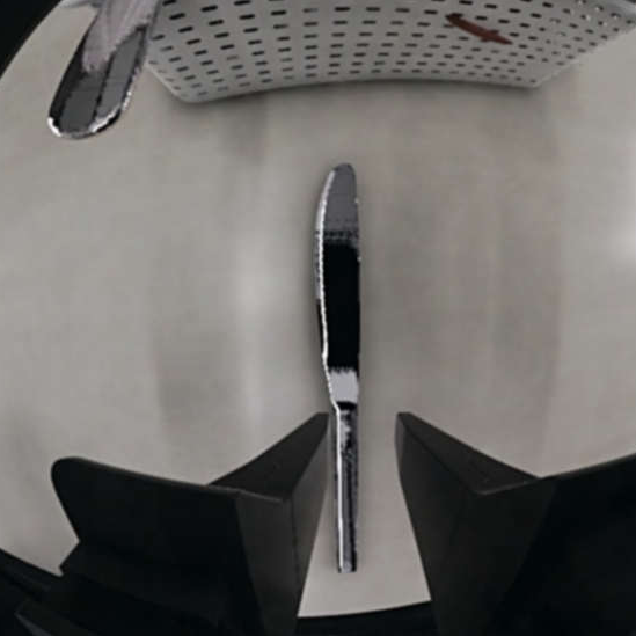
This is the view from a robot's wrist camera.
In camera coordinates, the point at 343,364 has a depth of 14.5 centimetres.
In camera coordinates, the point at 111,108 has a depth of 4.5 centimetres.
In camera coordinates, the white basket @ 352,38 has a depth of 9.3 centimetres.
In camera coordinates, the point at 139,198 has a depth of 13.6 centimetres.
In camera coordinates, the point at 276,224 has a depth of 14.0 centimetres.
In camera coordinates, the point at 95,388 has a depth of 14.8 centimetres.
